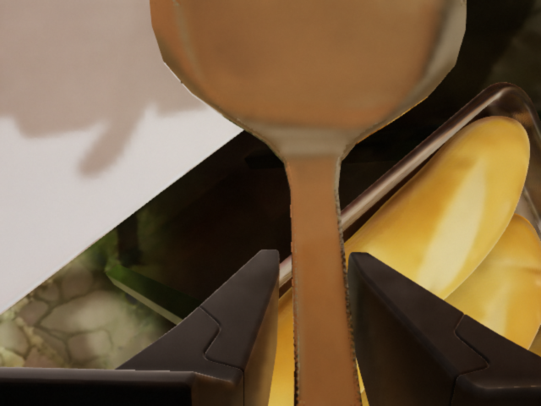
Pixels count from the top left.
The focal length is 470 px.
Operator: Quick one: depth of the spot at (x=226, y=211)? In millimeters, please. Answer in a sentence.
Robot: The spot at (x=226, y=211) is at a depth of 1186 millimeters.
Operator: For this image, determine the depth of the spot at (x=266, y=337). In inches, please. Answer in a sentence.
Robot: Along the camera's viewing axis, the spot at (x=266, y=337) is 3.1 inches out.
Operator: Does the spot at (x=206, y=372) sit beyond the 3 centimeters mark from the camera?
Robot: Yes.
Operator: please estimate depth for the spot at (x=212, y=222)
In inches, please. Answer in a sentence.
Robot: In camera coordinates, the spot at (x=212, y=222) has a depth of 46.1 inches.
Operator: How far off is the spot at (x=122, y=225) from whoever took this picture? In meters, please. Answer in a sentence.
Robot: From where the picture was taken, the spot at (x=122, y=225) is about 1.078 meters away.
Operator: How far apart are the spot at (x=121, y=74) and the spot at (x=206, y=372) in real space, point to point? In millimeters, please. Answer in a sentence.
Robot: Going straight from the spot at (x=121, y=74) to the spot at (x=206, y=372) covers 192 millimeters.
